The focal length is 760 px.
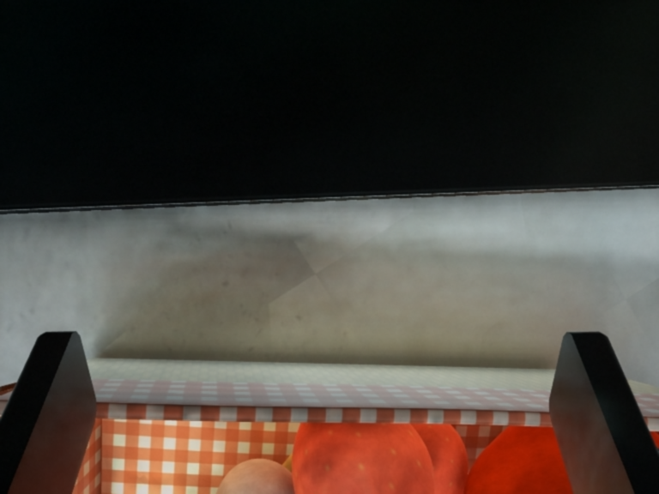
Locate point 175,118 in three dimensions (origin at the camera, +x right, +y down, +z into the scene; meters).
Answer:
(-0.057, -0.047, 0.283)

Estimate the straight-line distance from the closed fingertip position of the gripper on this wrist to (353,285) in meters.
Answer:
0.177

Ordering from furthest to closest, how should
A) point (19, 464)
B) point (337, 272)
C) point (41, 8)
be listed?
point (337, 272)
point (41, 8)
point (19, 464)

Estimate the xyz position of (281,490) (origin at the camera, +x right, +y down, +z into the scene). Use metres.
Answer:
(-0.017, 0.084, 0.263)

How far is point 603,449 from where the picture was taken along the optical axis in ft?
0.381

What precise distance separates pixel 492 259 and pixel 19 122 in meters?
0.199

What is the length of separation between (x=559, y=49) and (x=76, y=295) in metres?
0.217

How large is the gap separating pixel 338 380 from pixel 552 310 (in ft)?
0.375

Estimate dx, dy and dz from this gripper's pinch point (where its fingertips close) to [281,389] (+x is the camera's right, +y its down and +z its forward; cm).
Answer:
(-1.5, 3.3, 10.7)

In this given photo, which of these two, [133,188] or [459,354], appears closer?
[133,188]

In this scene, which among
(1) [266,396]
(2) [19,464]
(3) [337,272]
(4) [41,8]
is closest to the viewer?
(2) [19,464]

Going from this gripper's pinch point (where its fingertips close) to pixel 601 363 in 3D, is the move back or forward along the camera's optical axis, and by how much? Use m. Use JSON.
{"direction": "back", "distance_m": 0.026}

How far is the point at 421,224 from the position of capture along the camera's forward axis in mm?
327

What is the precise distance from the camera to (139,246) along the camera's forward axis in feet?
1.024

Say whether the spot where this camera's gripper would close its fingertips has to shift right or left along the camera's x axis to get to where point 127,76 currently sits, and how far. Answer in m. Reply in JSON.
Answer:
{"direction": "left", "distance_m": 0.073}

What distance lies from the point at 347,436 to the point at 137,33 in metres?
0.160

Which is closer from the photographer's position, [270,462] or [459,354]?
[270,462]

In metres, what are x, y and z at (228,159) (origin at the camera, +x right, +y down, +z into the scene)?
(-0.038, -0.033, 0.288)

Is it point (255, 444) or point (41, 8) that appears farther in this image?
point (255, 444)

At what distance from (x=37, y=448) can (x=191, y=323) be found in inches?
8.12

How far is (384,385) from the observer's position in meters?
0.278

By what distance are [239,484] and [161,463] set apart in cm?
7.2

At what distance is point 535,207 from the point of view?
0.333 metres

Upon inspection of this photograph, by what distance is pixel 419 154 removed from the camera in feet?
0.977

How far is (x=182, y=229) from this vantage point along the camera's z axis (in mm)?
313

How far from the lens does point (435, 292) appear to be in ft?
1.094

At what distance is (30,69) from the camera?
27.3cm
